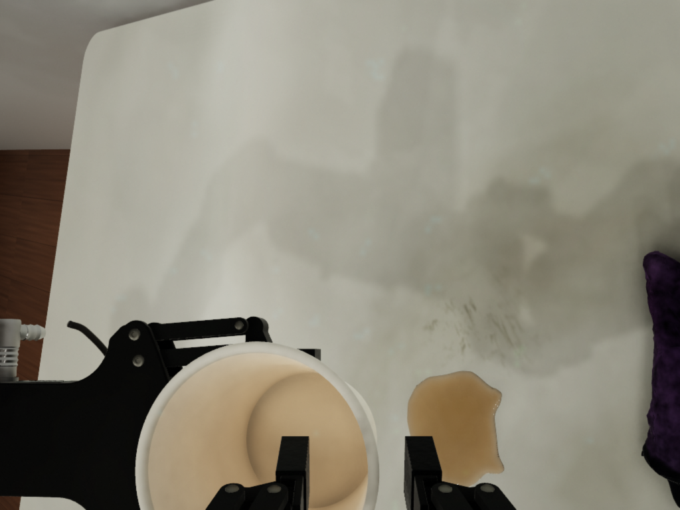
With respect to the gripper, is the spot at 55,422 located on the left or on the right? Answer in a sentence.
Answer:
Relative to my fingers, the spot at 55,422 is on my left.
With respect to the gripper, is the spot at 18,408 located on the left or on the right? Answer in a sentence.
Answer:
Relative to my fingers, the spot at 18,408 is on my left.
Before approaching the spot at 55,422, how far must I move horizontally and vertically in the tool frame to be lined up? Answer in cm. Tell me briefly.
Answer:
The gripper should go 11.4 centimetres left and 1.7 centimetres down.
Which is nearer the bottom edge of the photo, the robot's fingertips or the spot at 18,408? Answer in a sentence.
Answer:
The robot's fingertips are closer to the bottom edge than the spot at 18,408.
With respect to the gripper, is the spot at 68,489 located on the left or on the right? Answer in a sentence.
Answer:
Relative to my fingers, the spot at 68,489 is on my left.
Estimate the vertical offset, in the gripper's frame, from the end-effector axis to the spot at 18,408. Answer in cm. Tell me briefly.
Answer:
It's 1.3 centimetres down.
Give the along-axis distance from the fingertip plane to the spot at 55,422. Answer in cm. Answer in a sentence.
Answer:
The fingertips would come level with the spot at 55,422 after a forward move of 6.3 centimetres.
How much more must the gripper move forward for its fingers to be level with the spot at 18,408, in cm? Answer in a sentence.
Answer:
The spot at 18,408 lies ahead of the gripper tips, along the gripper axis, by 6.6 centimetres.
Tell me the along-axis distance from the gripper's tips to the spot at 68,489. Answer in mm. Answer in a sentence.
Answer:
Moving straight along its axis, the tool tip reaches the level of the spot at 68,489 after 54 millimetres.
